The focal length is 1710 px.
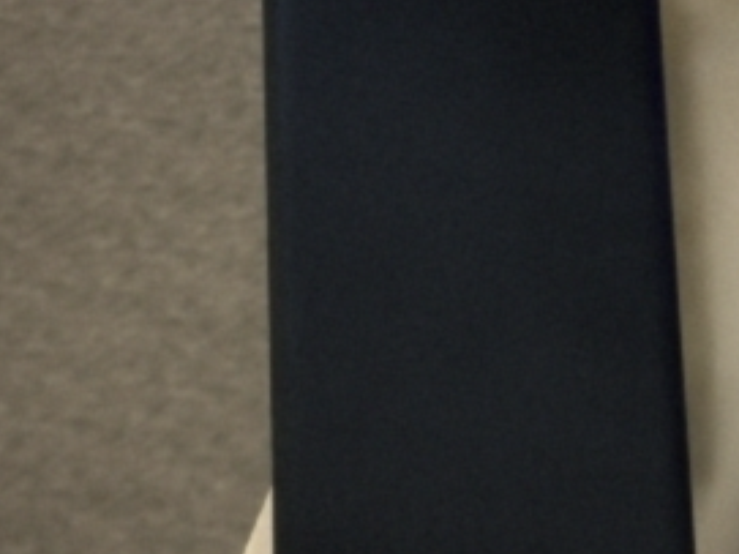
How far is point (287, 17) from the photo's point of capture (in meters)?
0.316

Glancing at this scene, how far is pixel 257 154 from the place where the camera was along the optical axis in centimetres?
112.1

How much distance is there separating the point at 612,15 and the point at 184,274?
0.816m

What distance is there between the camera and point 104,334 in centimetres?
110.7

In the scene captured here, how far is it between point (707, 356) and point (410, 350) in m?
0.077

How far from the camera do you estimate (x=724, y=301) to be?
35.1cm

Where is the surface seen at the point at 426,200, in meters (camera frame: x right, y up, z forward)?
(0.010, 0.014, 0.309)

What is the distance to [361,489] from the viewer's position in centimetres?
30.1

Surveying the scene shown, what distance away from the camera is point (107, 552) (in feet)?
3.561

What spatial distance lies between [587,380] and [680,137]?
0.255 ft

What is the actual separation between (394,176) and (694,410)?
0.086 meters

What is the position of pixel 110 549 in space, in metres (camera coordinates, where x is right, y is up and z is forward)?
(-0.161, -0.170, 1.086)

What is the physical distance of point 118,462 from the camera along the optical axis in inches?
43.06

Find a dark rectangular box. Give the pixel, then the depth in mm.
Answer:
[454, 61], 313 mm

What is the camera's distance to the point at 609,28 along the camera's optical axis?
0.312 m
